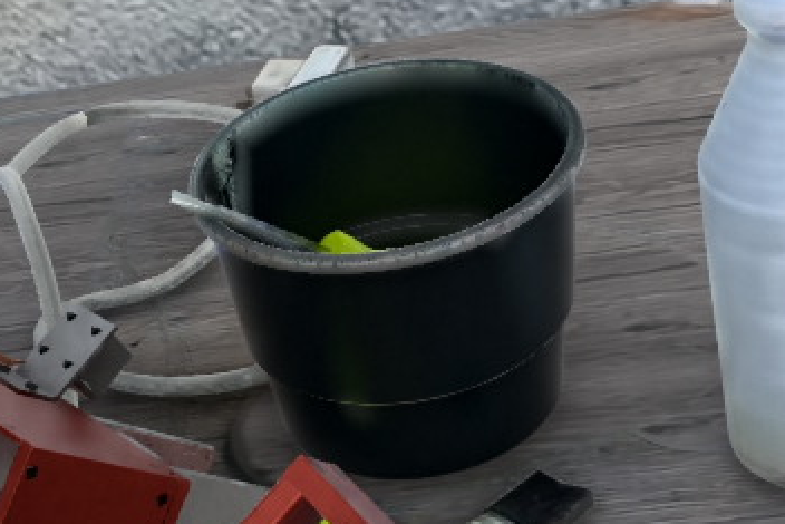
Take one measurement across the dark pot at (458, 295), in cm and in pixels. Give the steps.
True span: about 19.1 cm
Edge pixels: (388, 62), (388, 478)
Span in the image = 478 - 62 = 416 px
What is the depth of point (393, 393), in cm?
87.6
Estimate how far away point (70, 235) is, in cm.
115.2
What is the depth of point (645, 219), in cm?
104.6
